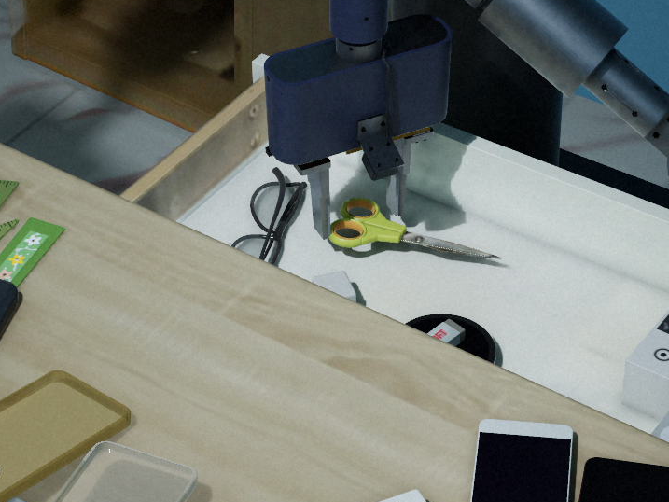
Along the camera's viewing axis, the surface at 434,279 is 1.89 metres out.
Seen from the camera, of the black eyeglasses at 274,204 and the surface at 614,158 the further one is the surface at 614,158.
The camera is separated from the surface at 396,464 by 1.59 metres.
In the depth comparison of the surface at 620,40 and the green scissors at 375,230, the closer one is the green scissors at 375,230.
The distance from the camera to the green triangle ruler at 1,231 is 1.79 metres.
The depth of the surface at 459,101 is 1.96 metres.
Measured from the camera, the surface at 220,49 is 3.22 metres away.
